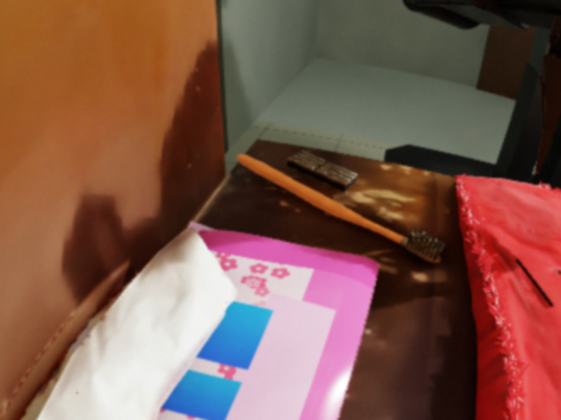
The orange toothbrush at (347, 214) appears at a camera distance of 28 centimeters.
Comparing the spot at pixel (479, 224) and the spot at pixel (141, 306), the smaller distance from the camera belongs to the spot at pixel (141, 306).
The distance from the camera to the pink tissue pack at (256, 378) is 14 centimeters.
